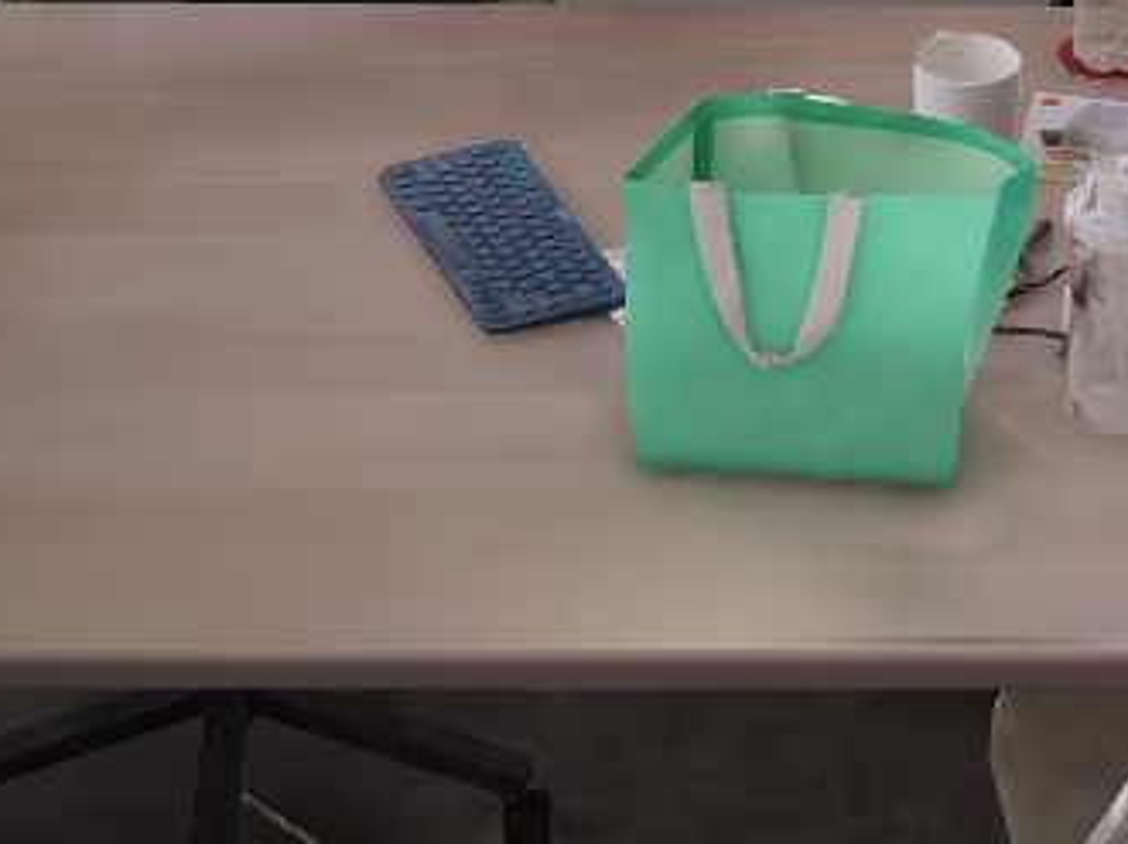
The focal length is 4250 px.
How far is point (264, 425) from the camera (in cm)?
315.3
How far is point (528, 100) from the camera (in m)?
3.60
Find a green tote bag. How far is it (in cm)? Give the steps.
Position in the image: (770, 278)
Edges: (625, 273), (1004, 296)
Size in the image = √((1004 - 625)² + (296 - 273)²) = 380 px
Physical size ≈ 27.5 cm
Depth = focal length · physical size / size in the image = 4250 · 27.5 / 380 = 307.6 cm
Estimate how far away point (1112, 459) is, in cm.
315.1
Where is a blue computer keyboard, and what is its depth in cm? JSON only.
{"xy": [493, 193], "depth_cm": 343.8}
